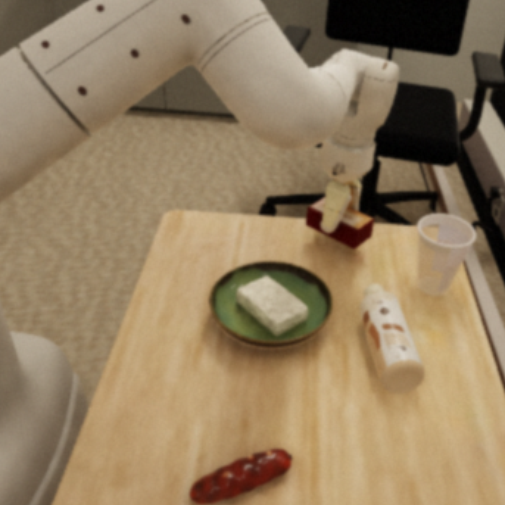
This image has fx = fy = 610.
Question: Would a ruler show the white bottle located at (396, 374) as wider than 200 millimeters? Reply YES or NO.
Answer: NO

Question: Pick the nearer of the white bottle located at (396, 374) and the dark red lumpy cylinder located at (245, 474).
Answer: the dark red lumpy cylinder

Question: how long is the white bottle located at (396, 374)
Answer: roughly 175 millimeters

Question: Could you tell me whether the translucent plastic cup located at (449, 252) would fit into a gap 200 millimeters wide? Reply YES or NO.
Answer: YES

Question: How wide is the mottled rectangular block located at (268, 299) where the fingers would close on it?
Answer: roughly 72 millimeters

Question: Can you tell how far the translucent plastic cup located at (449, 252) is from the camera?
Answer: roughly 1033 millimeters

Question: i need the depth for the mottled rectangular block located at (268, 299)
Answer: roughly 988 millimeters

